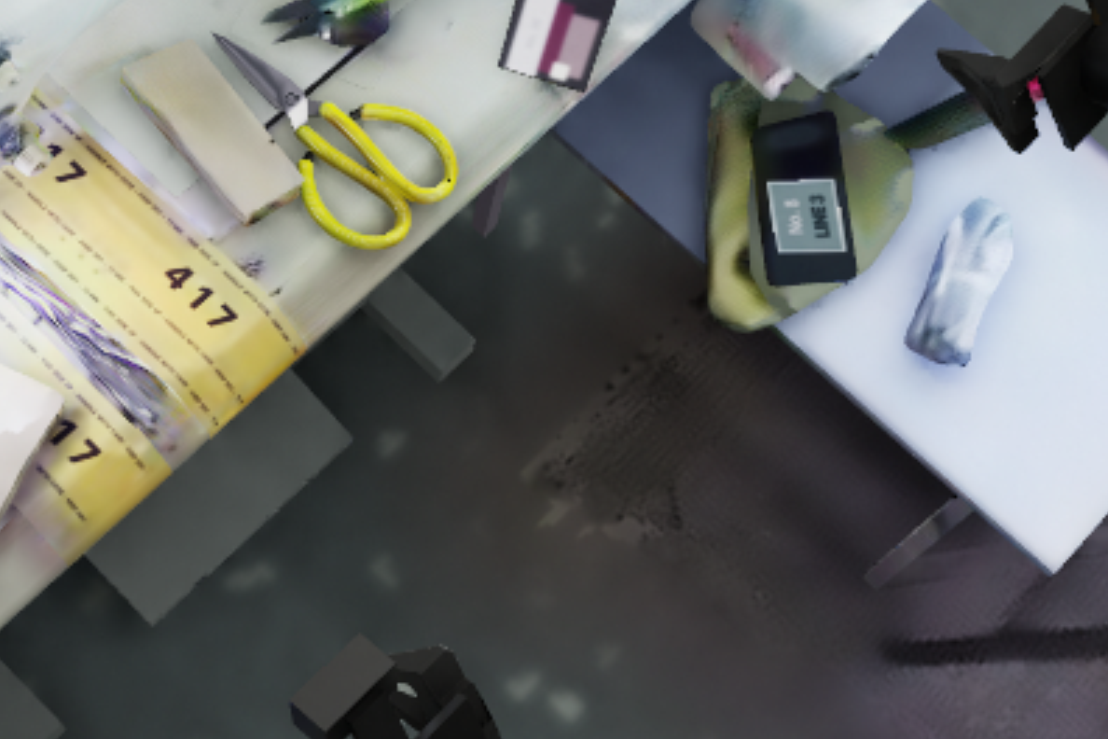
Which is further into the scene, the black phone or the thread snips? -> the black phone
How far is the thread snips near <348, 15> away from the black phone near <790, 205>? Give it in feet. -> 1.5 feet
Please work out how wide the black phone is. Give it in feet. -> 0.3 feet
The black phone — real length? Give it in feet. -> 0.5 feet
